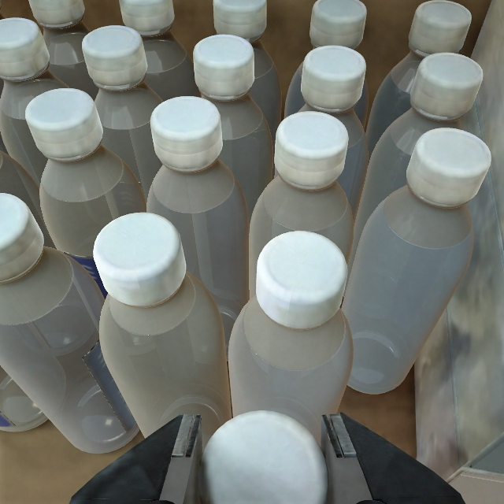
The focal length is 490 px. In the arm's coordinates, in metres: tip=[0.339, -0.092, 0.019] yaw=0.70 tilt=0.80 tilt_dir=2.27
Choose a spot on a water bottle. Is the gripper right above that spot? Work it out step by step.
Water bottle: pixel (422, 276)
Spot straight below the gripper: (260, 491)
Error right in the picture ≈ 0.079 m
Error up in the picture ≈ 0.100 m
Picture right, in the arm's axes = (cos(yaw), sin(yaw)) = (cos(0.70), sin(0.70)) = (0.765, 0.644)
Picture up, in the arm's axes = (-sin(yaw), cos(yaw)) = (-0.644, 0.765)
Move = error right · picture right + error up · picture up = 0.079 · (0.765, 0.644) + 0.100 · (-0.644, 0.765) = (-0.004, 0.127) m
Goal = tip + move = (0.339, -0.092) + (-0.004, 0.127) = (0.335, 0.035) m
Length of the move = √((-0.004)² + 0.127²) = 0.127 m
Lined up (within 0.02 m)? 0.127 ≥ 0.02, so no
